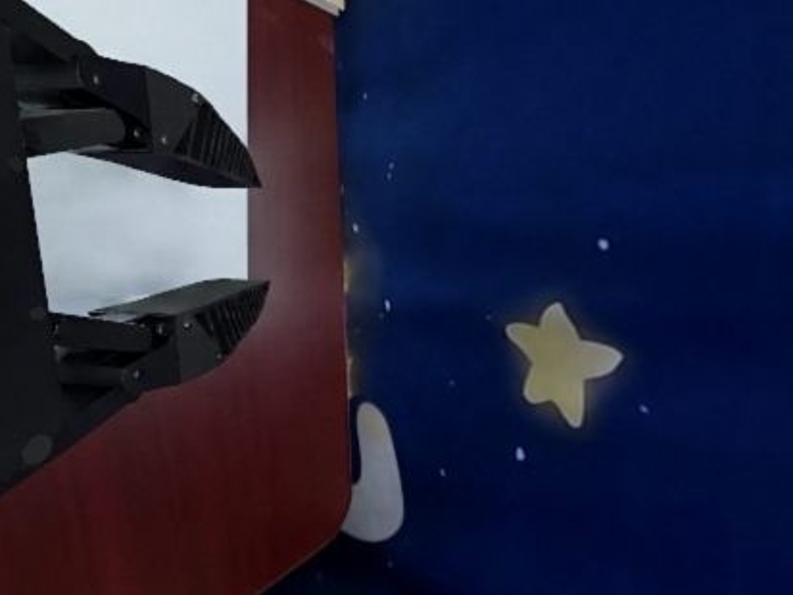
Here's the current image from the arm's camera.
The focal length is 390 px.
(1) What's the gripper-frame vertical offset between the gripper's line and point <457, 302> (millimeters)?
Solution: down: 49
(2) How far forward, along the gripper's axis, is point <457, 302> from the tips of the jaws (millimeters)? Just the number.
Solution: 118
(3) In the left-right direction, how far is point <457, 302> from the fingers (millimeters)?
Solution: right: 97
